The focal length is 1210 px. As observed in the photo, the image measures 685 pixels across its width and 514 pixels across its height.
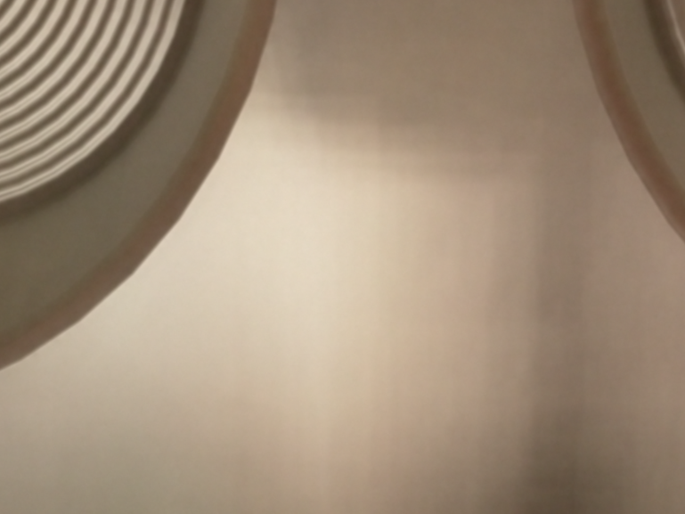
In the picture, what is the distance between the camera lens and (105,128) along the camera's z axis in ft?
0.325

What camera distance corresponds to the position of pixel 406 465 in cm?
7.5

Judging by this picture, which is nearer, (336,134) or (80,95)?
(336,134)

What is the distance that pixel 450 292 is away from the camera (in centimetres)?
7.3

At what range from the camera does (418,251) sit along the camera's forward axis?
2.85 inches

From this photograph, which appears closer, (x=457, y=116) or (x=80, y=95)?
(x=457, y=116)

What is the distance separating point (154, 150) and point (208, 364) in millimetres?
19

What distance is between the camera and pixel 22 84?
9.9 centimetres

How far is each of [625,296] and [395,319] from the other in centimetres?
1.4

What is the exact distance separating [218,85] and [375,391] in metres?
0.021

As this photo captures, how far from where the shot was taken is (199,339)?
0.074 metres

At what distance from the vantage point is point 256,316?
74 millimetres

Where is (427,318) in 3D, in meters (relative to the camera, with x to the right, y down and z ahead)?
(0.005, 0.004, 0.073)

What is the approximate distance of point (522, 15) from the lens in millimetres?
70

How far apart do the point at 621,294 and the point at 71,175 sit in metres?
0.048

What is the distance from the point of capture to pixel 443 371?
7.3 cm

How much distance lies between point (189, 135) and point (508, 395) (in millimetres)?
26

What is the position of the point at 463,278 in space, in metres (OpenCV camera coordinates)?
(0.007, 0.001, 0.073)

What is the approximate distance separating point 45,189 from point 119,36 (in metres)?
0.014

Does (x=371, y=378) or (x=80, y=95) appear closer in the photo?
(x=371, y=378)

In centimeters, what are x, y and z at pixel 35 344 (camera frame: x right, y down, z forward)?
(-1.9, 0.5, 7.5)
